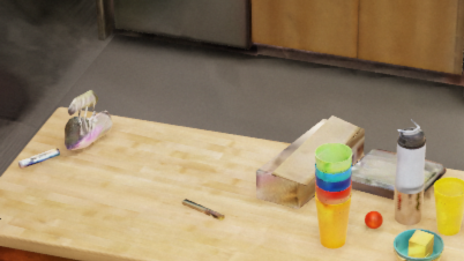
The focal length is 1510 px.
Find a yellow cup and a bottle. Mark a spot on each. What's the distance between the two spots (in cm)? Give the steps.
Yellow cup: pixel (448, 210), depth: about 368.4 cm
Bottle: pixel (411, 216), depth: about 375.3 cm
Difference across the image: about 8.9 cm
Depth difference = 375.3 - 368.4 = 6.9 cm
Straight-line distance = sqrt(difference across the image^2 + depth difference^2) = sqrt(8.9^2 + 6.9^2) = 11.3 cm
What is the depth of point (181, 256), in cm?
364.6
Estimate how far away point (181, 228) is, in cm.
374.2
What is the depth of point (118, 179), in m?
3.909
